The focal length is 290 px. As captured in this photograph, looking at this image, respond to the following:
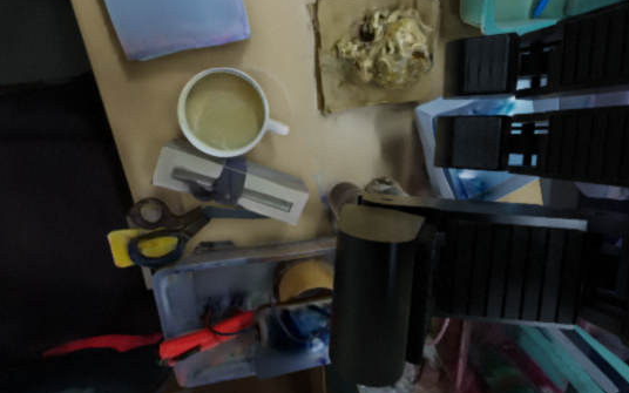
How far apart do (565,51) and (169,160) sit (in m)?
0.295

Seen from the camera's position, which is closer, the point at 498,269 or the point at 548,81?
the point at 498,269

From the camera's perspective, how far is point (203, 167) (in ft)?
0.966

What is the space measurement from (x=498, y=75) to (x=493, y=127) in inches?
0.77

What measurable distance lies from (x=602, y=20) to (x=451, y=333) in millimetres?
470

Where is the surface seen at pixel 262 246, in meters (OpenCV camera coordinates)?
(-0.072, 0.062, 0.396)

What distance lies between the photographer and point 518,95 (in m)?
0.118

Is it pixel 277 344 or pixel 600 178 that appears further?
pixel 277 344

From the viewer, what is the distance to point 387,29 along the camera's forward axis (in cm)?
29.1

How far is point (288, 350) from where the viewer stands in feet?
1.220

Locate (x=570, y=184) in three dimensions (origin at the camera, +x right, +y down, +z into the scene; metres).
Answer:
(0.381, -0.024, 0.460)

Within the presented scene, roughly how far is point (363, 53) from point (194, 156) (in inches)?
8.36

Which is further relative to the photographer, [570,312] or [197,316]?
[197,316]

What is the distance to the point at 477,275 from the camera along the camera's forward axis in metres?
0.067

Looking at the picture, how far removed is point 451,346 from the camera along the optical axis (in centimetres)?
47.4

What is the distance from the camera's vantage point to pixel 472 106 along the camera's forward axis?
312 millimetres

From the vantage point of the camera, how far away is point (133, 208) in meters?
0.340

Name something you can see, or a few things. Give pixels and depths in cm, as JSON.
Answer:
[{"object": "red curved strip", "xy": [117, 341], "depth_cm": 58.2}]
